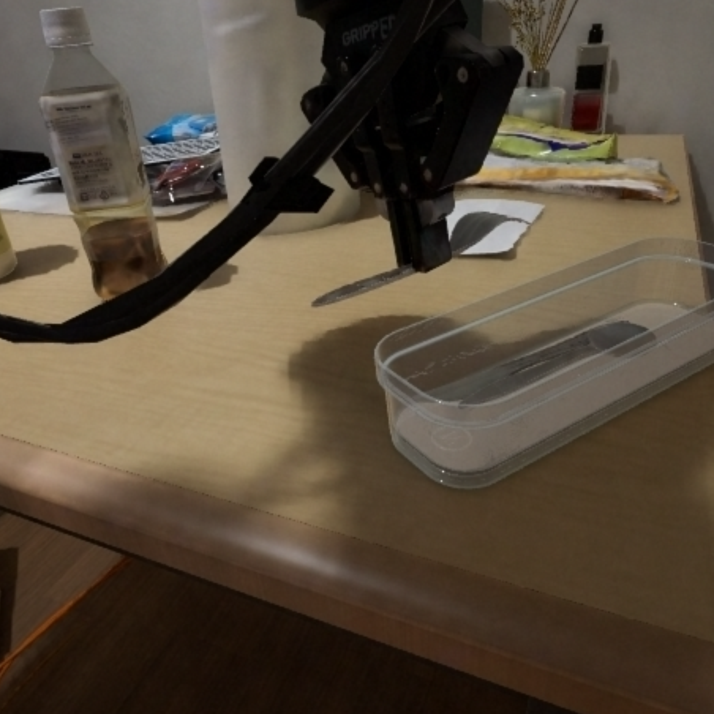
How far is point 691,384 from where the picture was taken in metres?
0.358

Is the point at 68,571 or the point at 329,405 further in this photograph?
the point at 68,571

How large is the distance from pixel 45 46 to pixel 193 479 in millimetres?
1359

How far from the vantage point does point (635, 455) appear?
1.008 feet

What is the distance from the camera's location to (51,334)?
0.158m

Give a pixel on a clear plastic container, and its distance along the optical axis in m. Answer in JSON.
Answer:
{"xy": [661, 283], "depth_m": 0.423}

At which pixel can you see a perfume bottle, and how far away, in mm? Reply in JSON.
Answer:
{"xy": [596, 81], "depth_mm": 880}

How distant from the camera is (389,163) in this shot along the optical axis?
300 mm

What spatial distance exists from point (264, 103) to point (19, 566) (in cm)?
114.3

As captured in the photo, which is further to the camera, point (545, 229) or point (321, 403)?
point (545, 229)

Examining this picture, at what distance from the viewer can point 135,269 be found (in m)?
0.497

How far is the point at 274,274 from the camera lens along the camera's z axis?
54.2 centimetres

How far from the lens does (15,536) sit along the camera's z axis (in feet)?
4.327

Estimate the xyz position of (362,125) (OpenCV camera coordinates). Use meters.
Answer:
(0.002, -0.110, 0.288)

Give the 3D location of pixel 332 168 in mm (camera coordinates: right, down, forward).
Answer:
(-26, -195, 625)

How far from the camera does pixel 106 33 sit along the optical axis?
3.981ft

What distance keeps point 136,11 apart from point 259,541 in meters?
1.230

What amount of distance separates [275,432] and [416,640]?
5.41 inches

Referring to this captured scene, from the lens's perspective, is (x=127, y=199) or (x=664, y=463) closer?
(x=664, y=463)

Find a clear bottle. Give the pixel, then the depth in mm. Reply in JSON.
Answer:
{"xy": [106, 207], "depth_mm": 467}
